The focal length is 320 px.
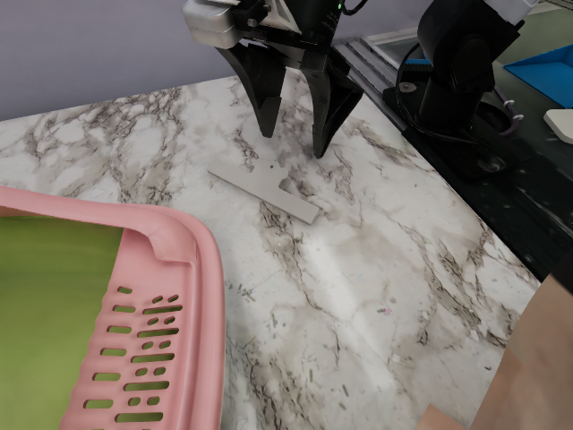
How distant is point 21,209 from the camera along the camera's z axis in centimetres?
19.5

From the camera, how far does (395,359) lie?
9.56 inches

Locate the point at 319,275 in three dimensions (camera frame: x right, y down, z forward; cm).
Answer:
(3.0, 5.6, 29.1)

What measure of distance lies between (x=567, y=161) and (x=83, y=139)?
61.9 centimetres

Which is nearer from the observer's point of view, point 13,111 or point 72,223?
point 72,223

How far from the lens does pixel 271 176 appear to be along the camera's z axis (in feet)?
1.157

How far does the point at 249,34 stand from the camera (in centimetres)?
27.3

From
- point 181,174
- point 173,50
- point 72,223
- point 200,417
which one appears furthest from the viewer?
point 173,50

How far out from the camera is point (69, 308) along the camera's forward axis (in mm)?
277

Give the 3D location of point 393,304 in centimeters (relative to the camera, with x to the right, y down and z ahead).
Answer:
(9.2, 7.7, 27.1)

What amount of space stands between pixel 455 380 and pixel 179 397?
197mm

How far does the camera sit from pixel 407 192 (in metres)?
0.352

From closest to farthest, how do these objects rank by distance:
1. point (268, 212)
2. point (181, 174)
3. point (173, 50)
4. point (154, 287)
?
point (154, 287)
point (268, 212)
point (181, 174)
point (173, 50)

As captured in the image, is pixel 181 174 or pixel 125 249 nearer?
pixel 125 249

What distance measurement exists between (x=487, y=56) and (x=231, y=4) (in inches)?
9.69

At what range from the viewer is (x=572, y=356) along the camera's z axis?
0.100 metres

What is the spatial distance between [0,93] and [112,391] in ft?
1.911

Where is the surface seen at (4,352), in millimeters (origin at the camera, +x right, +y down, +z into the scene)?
(-228, 111, 255)

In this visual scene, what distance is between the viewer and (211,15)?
0.208 metres

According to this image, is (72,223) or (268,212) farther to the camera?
(268,212)

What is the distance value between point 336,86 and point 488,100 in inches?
11.34

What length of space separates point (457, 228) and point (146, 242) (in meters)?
0.287

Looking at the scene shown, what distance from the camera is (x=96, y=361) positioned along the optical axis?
16.5cm
